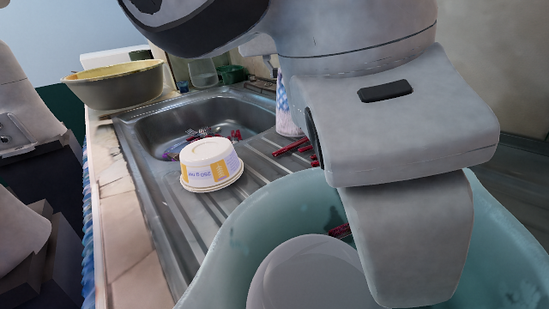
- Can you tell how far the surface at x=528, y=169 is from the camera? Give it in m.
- 0.329 meters
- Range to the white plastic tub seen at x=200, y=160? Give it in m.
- 0.373 meters
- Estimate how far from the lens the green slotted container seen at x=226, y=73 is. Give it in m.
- 0.920 meters
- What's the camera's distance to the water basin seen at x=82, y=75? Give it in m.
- 0.893 meters
